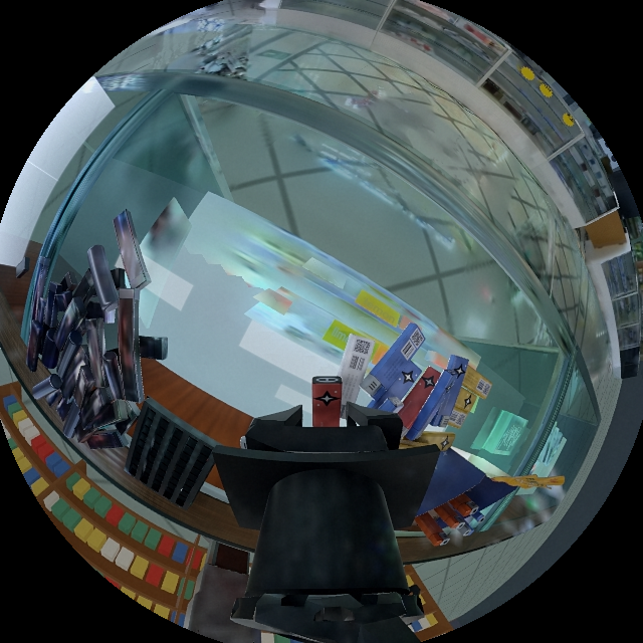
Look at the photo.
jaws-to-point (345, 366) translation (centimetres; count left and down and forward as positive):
[-1.9, -3.2, 2.4]
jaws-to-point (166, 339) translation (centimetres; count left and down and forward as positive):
[15.1, -5.8, 0.7]
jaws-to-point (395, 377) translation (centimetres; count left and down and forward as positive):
[-6.8, -1.9, 2.5]
